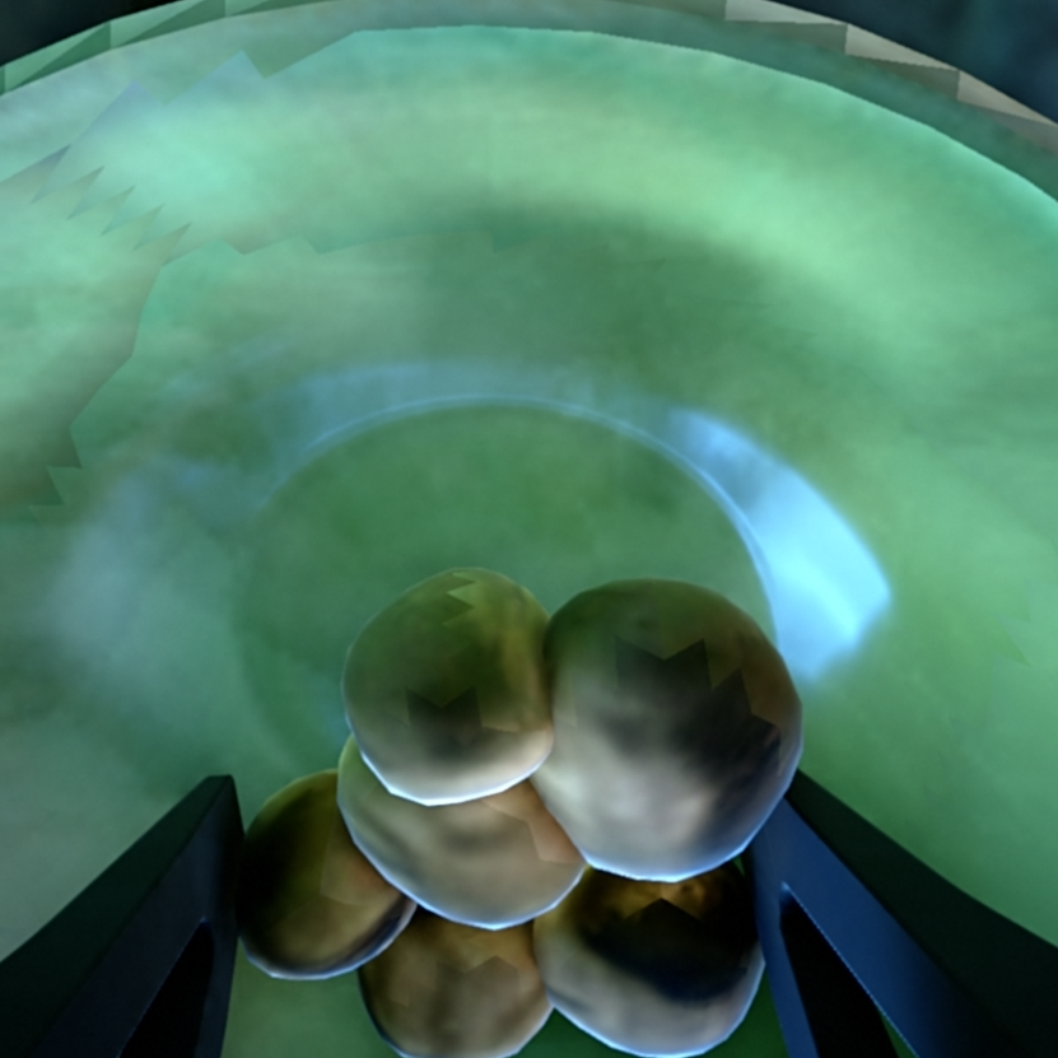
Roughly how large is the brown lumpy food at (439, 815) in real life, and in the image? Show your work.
Actual span ~ 5.4 cm
Edge pixels: (262, 807), (756, 831)
Apparent span = sqrt((756 - 262)**2 + (831 - 807)**2) = 495 px
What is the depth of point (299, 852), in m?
0.096
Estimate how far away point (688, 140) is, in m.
0.075
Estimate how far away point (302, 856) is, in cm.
9.6
